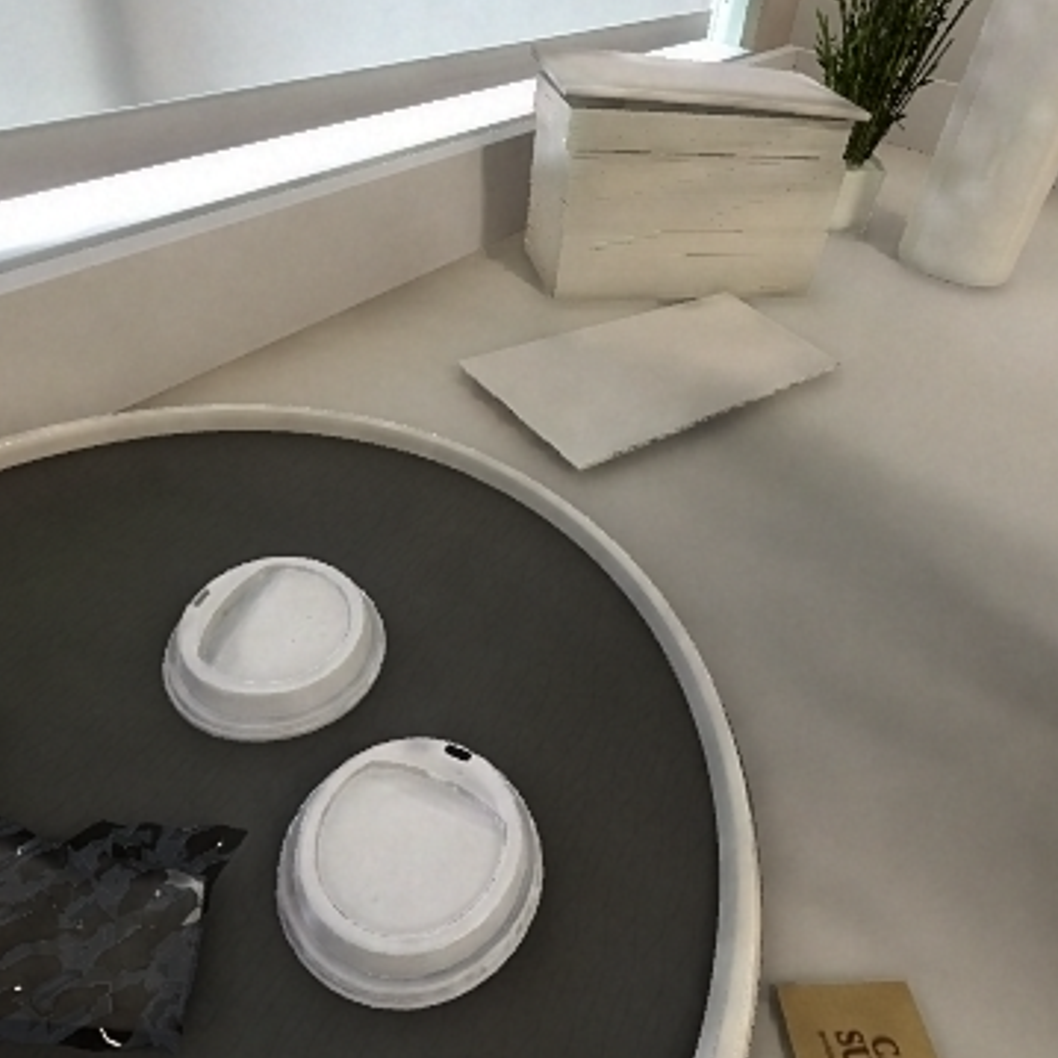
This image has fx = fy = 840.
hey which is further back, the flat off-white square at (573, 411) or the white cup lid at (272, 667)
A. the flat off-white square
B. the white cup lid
A. the flat off-white square
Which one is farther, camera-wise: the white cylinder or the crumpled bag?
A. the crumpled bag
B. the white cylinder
B. the white cylinder
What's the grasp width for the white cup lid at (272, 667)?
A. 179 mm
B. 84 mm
B. 84 mm
